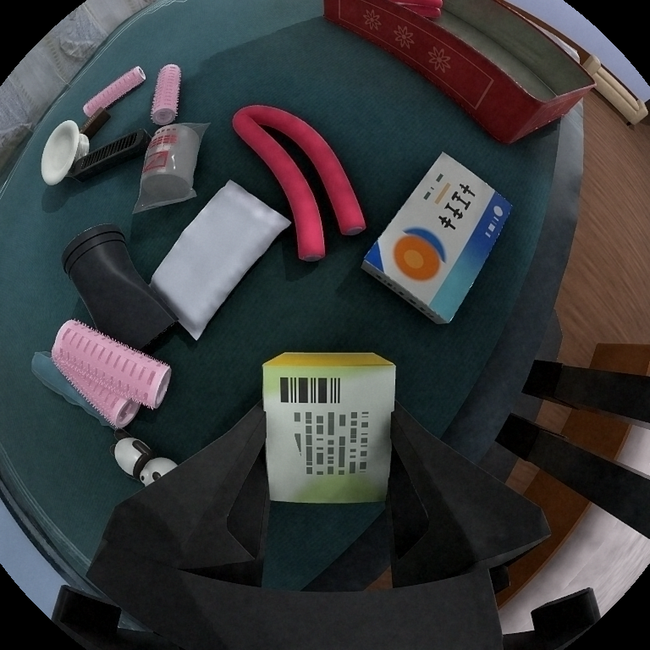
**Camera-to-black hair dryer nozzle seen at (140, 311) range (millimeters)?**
142

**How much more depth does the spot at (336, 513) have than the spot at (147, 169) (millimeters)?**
27

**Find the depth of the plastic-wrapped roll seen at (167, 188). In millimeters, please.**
136

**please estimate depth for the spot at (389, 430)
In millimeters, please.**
86

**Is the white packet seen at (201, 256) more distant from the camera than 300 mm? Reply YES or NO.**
NO

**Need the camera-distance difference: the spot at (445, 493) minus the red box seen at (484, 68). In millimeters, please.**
-65

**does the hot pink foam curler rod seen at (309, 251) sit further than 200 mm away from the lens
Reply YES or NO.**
NO

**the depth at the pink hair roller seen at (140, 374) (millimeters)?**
129

